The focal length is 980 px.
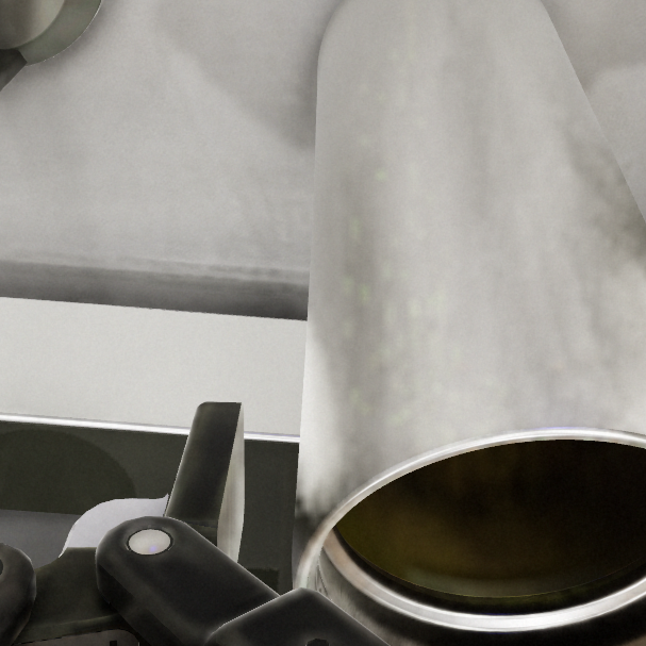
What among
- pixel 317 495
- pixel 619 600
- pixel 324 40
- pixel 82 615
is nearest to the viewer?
pixel 82 615

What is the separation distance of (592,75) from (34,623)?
256 mm

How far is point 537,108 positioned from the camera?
0.672ft

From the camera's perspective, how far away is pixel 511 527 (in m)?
0.21

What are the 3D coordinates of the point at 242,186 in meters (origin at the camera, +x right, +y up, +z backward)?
(-0.028, 0.047, -0.334)

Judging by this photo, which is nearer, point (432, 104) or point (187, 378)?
point (432, 104)

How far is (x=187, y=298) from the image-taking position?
36.5 centimetres

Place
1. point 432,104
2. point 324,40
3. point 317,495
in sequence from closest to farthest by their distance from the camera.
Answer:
point 317,495
point 432,104
point 324,40

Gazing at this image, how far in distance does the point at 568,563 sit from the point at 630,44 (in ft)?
0.58

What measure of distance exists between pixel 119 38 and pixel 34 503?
0.14 meters

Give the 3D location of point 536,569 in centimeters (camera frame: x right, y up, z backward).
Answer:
(4.2, -4.9, -19.6)

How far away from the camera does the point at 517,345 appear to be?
0.463ft

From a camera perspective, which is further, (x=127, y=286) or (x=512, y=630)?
(x=127, y=286)

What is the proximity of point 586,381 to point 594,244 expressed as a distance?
1.50 inches

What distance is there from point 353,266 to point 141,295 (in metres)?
0.20

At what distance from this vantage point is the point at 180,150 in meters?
0.33

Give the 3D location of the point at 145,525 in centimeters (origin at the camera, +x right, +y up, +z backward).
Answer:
(-2.1, -2.4, -11.5)

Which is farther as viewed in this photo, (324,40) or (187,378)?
(187,378)

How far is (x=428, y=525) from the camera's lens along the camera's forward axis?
0.20m

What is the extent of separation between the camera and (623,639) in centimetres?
17.9

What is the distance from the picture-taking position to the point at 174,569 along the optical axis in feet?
0.35

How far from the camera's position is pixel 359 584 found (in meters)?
0.18

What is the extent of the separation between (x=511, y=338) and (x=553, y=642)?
72 millimetres
